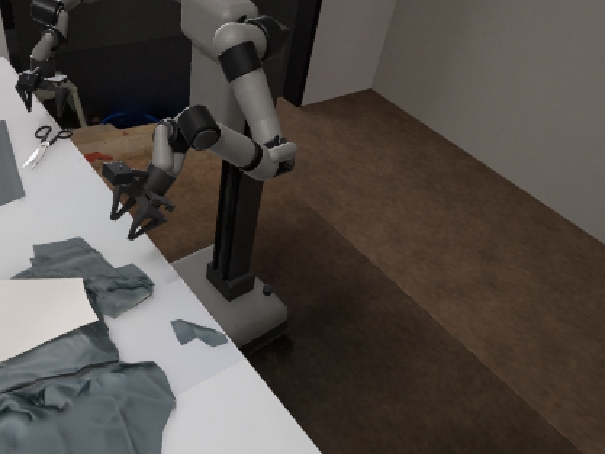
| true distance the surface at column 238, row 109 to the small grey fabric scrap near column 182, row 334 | 675 mm |
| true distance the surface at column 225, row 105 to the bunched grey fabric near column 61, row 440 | 923 mm |
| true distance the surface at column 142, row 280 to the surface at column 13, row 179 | 480 mm |
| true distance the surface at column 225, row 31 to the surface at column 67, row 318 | 677 mm |
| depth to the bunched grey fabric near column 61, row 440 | 835 mm |
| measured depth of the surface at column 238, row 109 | 1492 mm |
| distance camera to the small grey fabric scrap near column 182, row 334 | 1085 mm |
